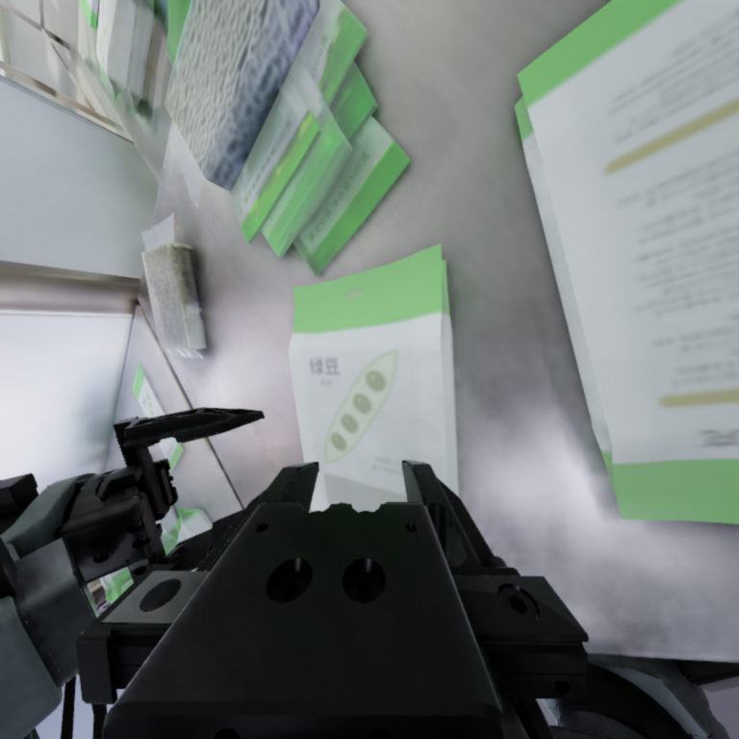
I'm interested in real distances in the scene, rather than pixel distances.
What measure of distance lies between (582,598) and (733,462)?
0.489 feet

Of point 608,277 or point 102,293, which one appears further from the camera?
point 102,293

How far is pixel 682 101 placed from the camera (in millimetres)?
96

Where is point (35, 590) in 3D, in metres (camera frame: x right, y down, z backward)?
(-0.123, 0.081, -0.081)

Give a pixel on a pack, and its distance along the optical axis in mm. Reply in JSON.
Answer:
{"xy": [137, 82], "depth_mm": 665}

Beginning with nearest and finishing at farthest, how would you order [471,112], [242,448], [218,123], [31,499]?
[31,499]
[471,112]
[218,123]
[242,448]

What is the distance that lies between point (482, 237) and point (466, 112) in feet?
0.289

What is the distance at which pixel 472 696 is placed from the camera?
2.0 cm

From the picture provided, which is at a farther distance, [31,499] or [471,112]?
[471,112]

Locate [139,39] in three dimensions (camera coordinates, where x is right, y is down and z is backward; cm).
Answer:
(-64.2, -91.9, -61.3)

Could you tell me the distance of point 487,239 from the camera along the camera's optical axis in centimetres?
16.6

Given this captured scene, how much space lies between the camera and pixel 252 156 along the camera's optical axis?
0.247m

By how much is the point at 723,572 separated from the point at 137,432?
1.227 feet

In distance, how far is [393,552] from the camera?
3.4 centimetres

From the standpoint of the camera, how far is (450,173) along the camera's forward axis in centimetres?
17.0

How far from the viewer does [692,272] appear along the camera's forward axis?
103mm

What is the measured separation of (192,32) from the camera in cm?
21.1

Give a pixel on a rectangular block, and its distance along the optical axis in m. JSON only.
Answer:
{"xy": [226, 59], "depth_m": 0.201}

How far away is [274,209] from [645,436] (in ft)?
1.155
